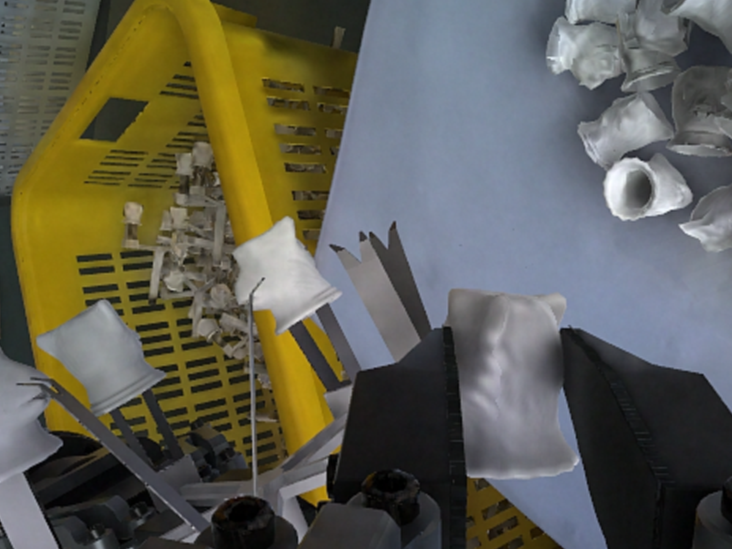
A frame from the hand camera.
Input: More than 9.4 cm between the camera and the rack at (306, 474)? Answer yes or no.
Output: yes
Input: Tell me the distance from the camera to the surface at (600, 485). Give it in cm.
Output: 10.0 cm
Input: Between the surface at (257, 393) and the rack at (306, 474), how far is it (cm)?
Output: 121.0 cm
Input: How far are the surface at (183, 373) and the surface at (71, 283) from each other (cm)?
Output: 20.5 cm
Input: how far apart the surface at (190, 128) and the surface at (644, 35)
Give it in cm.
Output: 74.8 cm
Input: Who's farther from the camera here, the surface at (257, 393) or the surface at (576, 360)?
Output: the surface at (257, 393)
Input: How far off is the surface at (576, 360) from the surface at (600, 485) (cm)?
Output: 2.2 cm
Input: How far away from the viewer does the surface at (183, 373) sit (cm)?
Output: 114.0 cm
